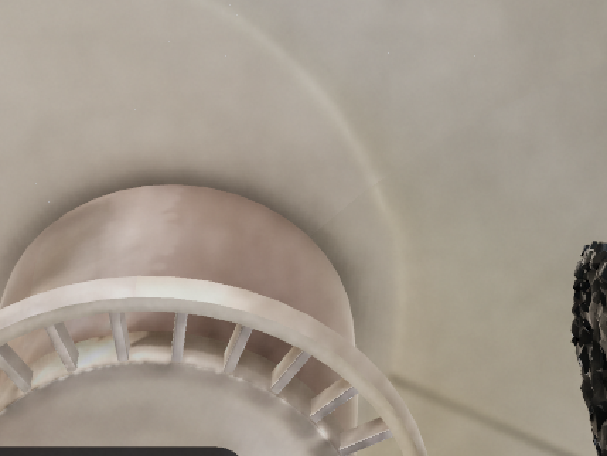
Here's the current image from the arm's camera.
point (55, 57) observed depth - 0.419 meters
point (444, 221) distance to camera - 0.450 meters
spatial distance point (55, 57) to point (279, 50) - 0.064 meters
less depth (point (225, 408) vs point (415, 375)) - point (225, 408)
